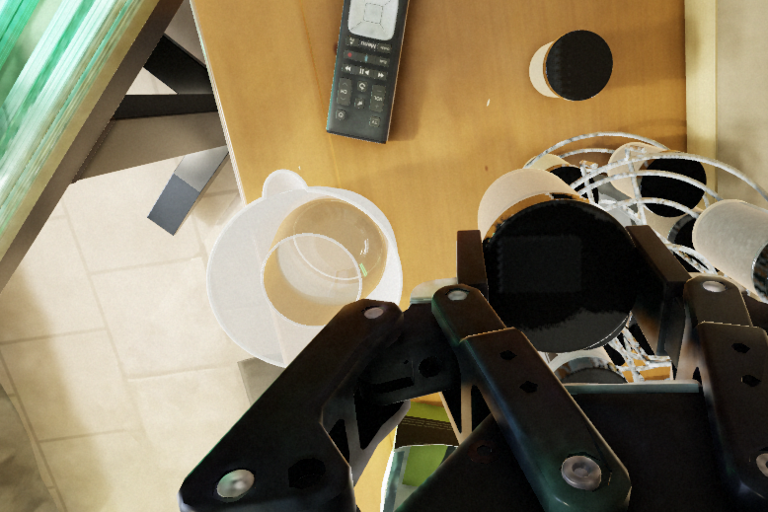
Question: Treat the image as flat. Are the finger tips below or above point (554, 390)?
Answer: The finger tips appear above point (554, 390) in the image.

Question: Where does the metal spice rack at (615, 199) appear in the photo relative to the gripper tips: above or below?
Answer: In the photo, the metal spice rack at (615, 199) is above the gripper tips.

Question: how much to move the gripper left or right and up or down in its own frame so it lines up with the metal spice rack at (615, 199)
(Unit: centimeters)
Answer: You'd move 11.1 centimeters to the right and 9.0 centimeters down.

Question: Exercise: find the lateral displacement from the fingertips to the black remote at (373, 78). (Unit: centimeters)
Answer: I'd say 9.1 centimeters to the left.

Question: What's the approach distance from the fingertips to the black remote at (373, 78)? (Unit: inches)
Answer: Still 11.7 inches.

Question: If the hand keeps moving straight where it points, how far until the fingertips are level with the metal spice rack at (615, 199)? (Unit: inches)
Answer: Roughly 11.9 inches.

